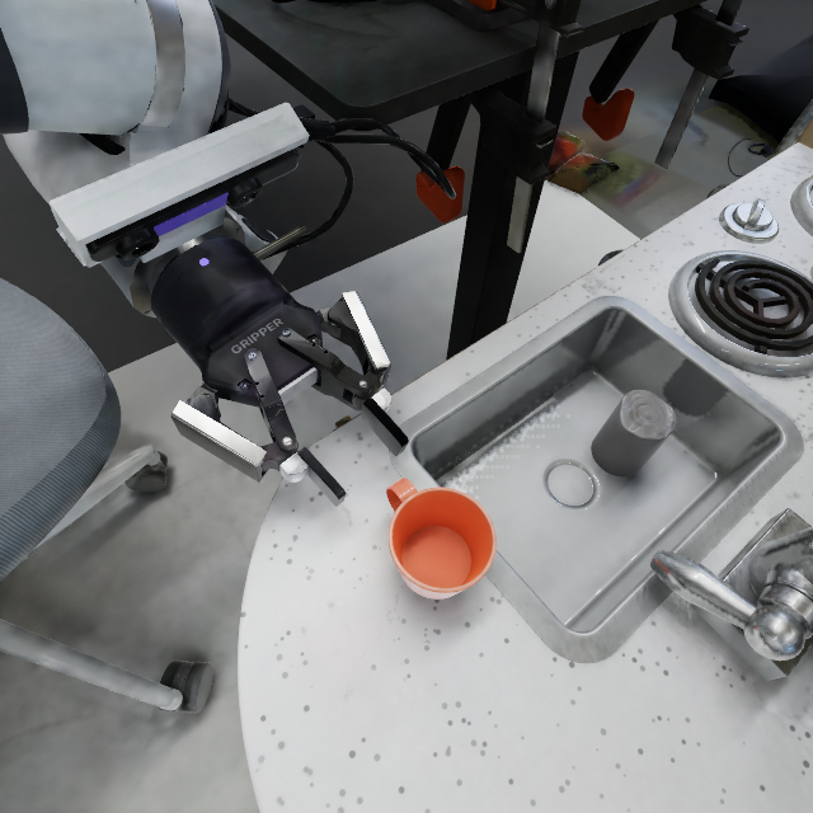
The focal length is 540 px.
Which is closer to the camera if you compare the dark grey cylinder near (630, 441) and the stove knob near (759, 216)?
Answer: the dark grey cylinder
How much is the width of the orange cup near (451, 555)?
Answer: 5.8 cm
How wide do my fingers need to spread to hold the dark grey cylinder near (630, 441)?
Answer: 4.2 cm
